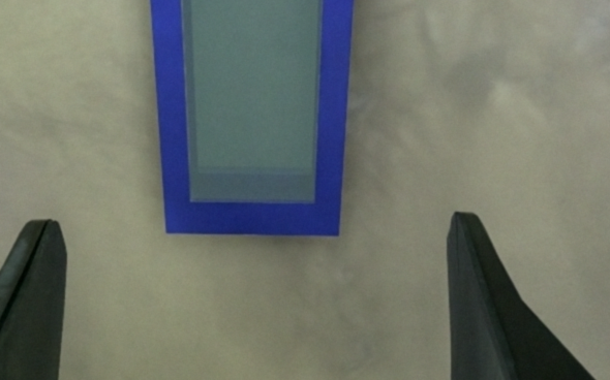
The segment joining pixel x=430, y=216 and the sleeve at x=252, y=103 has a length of 7.1 centimetres.
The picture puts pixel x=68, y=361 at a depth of 24.6 centimetres.
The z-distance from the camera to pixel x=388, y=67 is 20.2 centimetres.
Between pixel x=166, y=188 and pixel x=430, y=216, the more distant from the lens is pixel x=430, y=216.
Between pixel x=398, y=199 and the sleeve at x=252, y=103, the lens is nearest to the sleeve at x=252, y=103.
